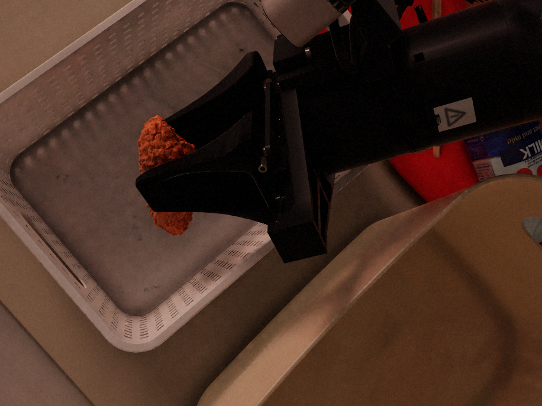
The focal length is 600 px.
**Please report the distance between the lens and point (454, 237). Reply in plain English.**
It's about 42 cm away.

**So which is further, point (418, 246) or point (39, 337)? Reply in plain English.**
Point (418, 246) is farther.

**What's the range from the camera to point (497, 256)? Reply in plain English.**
Looks like 40 cm.

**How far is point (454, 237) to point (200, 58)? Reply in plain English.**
I'd say 21 cm.

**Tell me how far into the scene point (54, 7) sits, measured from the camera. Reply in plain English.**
It's about 39 cm away.

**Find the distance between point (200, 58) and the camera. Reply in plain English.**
Estimated at 41 cm.

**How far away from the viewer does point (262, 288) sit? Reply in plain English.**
Looks like 41 cm.

